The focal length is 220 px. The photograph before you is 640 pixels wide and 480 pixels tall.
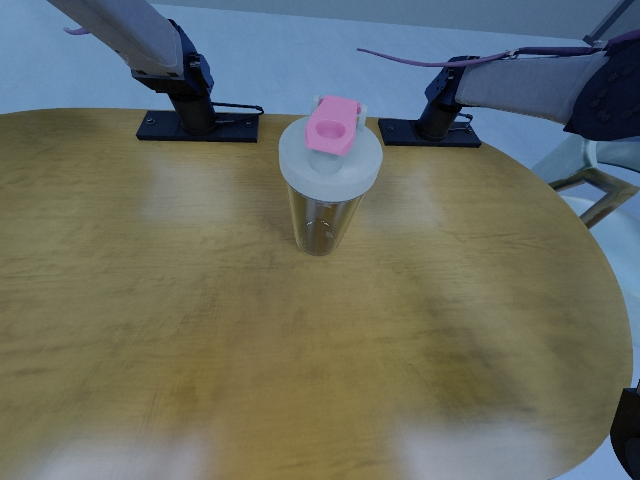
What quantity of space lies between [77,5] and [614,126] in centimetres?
42.5

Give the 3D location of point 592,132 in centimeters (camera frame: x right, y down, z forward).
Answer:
(21.3, -8.4, 17.2)

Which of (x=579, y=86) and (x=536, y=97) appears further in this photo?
(x=536, y=97)

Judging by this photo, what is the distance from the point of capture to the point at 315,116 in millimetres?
153

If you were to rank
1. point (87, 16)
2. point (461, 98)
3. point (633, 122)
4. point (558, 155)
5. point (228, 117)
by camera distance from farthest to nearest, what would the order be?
1. point (558, 155)
2. point (228, 117)
3. point (461, 98)
4. point (87, 16)
5. point (633, 122)

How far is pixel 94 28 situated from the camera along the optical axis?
205 mm

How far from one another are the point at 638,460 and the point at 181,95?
0.62 meters

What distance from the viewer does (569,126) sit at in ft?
0.65

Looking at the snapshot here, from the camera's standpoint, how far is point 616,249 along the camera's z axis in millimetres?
598

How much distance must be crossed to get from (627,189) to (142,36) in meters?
0.73

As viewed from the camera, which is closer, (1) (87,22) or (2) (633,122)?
(2) (633,122)

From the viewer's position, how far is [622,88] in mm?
157

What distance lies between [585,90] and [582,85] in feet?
0.08

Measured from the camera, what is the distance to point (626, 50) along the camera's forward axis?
0.508ft

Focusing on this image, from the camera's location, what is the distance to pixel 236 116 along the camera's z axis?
1.433 ft

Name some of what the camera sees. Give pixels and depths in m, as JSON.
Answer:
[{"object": "shaker bottle", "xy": [310, 218], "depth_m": 0.221}]

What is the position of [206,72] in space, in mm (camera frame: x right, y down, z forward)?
(-169, -250, 329)

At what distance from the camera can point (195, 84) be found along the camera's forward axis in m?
0.33
